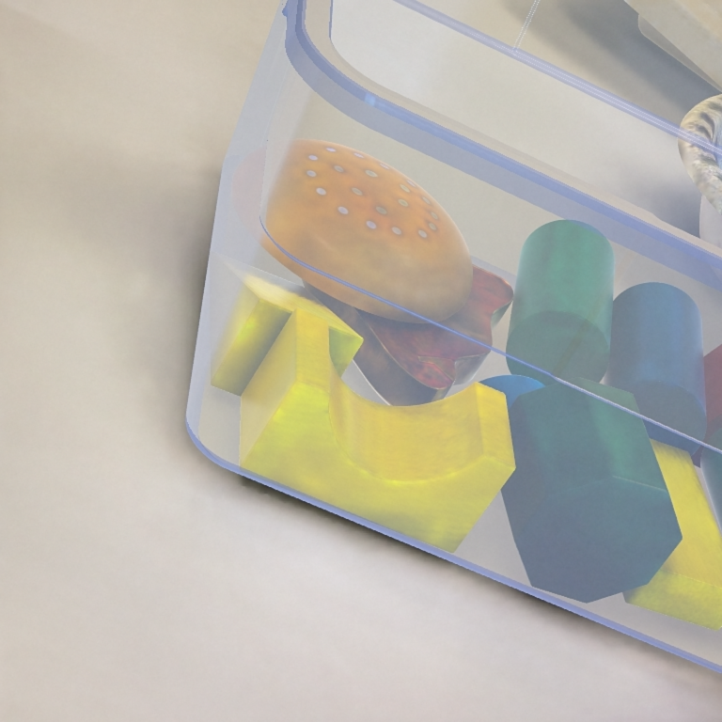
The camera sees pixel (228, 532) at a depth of 47.9 cm.
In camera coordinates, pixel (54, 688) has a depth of 41.2 cm.
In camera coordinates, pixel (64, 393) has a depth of 49.1 cm.
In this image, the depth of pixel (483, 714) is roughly 47.1 cm.
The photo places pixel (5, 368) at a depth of 48.7 cm.
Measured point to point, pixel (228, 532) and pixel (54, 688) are 7.7 cm apart.
